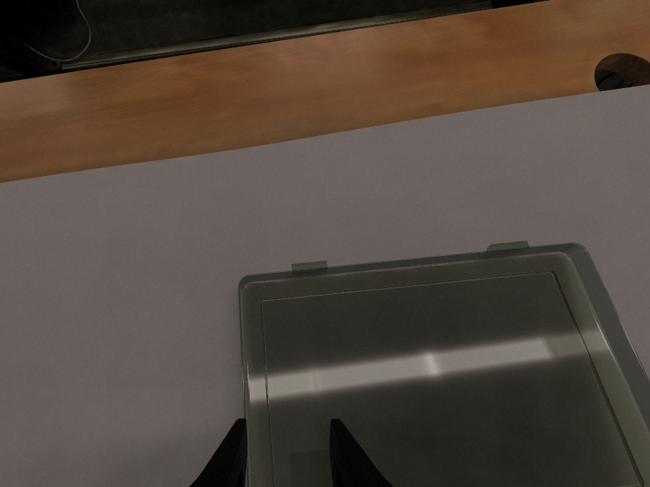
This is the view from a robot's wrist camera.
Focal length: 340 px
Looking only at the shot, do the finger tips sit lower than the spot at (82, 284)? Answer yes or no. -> yes
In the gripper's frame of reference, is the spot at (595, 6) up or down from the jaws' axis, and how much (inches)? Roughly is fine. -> up 8
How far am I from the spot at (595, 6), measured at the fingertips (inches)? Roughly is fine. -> 16
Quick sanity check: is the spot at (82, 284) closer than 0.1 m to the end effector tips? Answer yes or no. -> no
